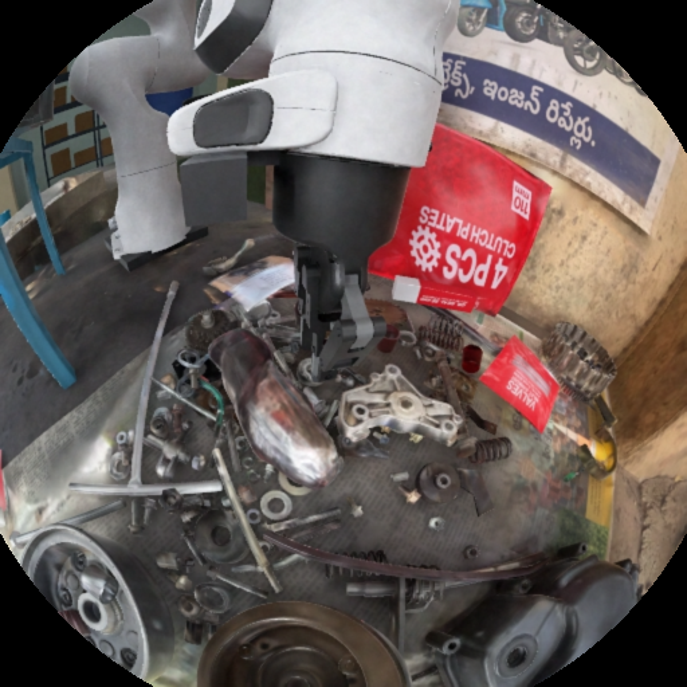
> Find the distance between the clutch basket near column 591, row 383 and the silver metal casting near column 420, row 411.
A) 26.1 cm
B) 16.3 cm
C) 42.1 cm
A
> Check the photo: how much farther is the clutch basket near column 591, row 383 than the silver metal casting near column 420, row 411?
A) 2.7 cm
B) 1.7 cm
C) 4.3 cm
C
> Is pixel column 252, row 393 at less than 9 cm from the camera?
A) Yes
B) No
B
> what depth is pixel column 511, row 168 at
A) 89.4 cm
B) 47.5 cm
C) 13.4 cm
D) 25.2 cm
D
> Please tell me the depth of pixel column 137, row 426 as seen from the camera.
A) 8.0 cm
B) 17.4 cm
B
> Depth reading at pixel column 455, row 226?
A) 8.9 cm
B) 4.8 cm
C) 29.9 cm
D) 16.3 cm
C
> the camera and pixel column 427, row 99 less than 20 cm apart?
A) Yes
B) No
A
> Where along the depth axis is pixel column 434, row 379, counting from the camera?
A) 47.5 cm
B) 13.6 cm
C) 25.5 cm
C
